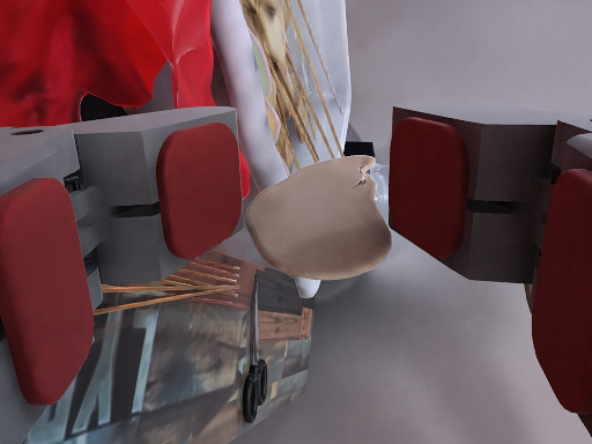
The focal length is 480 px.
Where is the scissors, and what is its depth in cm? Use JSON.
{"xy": [253, 391], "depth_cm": 53.3}
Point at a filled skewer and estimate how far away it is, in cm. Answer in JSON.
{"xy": [273, 49], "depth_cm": 29.2}
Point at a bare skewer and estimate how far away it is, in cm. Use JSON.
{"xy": [134, 288], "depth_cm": 28.8}
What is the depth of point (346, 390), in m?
0.861
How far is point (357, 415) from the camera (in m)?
0.848
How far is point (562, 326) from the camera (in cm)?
6.6
